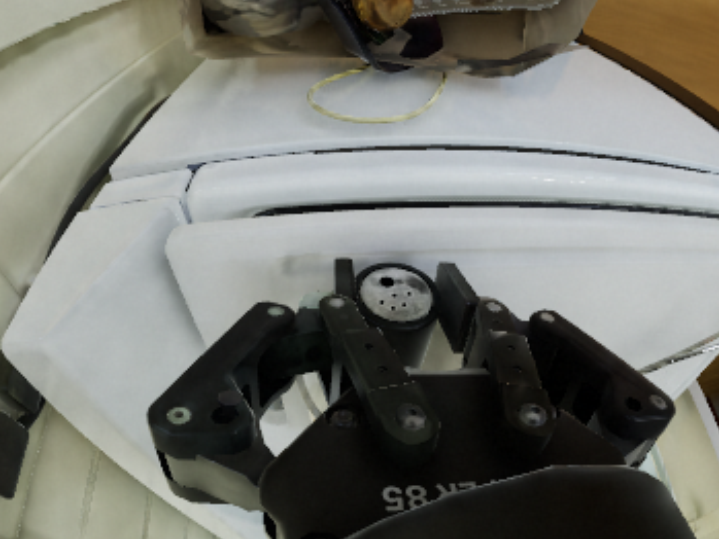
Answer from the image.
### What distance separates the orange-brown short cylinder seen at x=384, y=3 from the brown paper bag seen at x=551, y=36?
0.132 m

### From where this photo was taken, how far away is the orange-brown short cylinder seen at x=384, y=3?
0.284 m

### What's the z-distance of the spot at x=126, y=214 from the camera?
0.183 m

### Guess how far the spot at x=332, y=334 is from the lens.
0.109 m

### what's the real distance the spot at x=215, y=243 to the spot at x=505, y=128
0.185 m

